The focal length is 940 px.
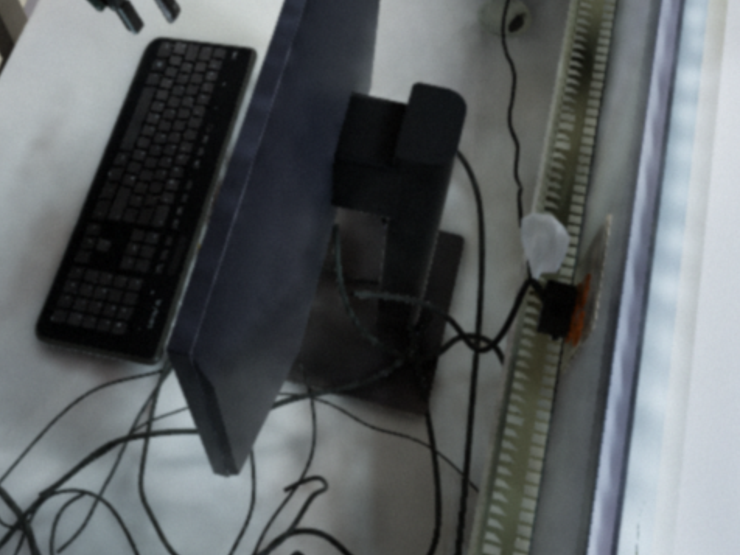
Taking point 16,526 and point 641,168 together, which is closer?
point 641,168

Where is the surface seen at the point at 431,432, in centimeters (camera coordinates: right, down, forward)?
(6.8, 17.5, 107.5)

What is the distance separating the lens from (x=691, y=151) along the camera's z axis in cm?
74.5

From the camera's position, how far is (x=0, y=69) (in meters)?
1.969

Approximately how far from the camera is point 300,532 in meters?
1.026

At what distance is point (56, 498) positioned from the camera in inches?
40.73

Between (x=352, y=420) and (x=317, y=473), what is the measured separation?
0.071m

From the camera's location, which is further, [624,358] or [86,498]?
[86,498]

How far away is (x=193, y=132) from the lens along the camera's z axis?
1197mm

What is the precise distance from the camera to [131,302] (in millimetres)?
1099

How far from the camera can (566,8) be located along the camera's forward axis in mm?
1332

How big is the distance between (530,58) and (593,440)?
0.728 meters

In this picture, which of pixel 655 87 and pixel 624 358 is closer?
pixel 624 358

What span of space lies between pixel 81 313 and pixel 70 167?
0.218 m

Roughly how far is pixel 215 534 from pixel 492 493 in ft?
1.031

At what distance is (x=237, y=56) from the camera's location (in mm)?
1247

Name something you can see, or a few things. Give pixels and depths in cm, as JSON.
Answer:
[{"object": "black keyboard", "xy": [131, 237], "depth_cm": 113.6}]

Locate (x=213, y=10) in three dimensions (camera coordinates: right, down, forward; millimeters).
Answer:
(-221, -379, 1311)
